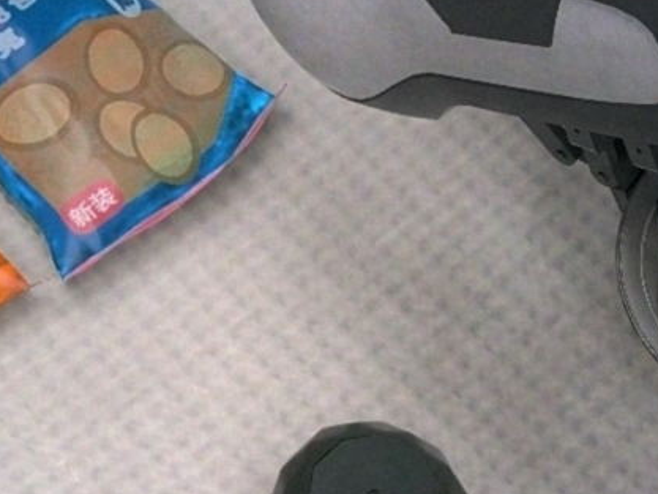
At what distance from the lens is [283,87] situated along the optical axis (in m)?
1.022

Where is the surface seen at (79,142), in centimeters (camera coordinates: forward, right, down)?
(99.4, -9.7, -4.0)

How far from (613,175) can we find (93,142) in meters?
0.201

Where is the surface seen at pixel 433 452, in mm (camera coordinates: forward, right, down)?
(902, 37, 72)

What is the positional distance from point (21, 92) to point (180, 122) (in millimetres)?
64

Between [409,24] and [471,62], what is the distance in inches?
0.92

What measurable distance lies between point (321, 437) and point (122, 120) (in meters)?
0.171

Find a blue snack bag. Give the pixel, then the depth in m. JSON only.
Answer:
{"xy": [57, 128], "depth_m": 0.996}

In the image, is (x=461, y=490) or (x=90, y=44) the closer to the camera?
(x=461, y=490)

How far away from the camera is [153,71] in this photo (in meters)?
1.014

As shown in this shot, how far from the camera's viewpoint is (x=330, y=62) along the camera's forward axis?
0.709m

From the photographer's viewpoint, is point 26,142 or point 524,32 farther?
point 26,142

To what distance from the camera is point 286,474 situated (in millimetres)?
900

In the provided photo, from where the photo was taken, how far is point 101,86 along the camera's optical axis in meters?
1.004

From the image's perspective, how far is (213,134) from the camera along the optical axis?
1016 mm

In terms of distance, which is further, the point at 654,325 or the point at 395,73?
the point at 654,325

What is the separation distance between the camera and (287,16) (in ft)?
2.321

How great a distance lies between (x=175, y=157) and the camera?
1005 mm
